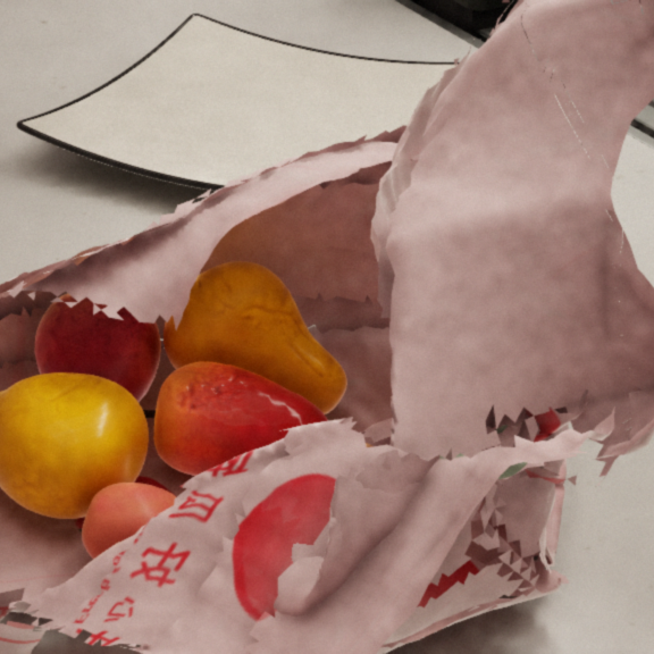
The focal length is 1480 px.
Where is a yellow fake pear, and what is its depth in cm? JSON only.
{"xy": [95, 418], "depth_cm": 57.9}
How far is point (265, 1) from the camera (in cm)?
112.5
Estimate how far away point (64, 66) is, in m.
1.02
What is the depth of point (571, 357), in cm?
52.8
